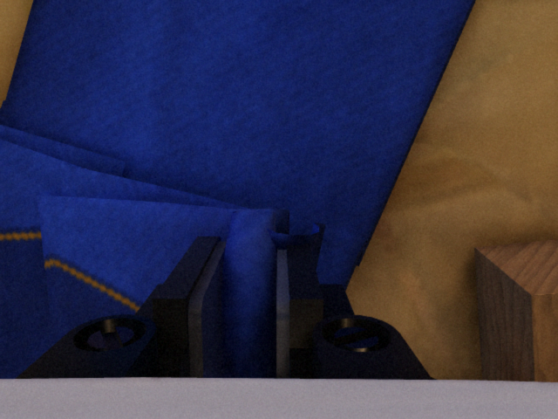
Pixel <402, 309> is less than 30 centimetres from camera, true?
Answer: yes
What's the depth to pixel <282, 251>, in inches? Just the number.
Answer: 3.6
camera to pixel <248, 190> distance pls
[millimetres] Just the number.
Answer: 134
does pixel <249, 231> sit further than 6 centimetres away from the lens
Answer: yes
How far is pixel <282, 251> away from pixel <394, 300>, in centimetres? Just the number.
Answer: 6.6
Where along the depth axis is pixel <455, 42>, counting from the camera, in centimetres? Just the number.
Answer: 11.9
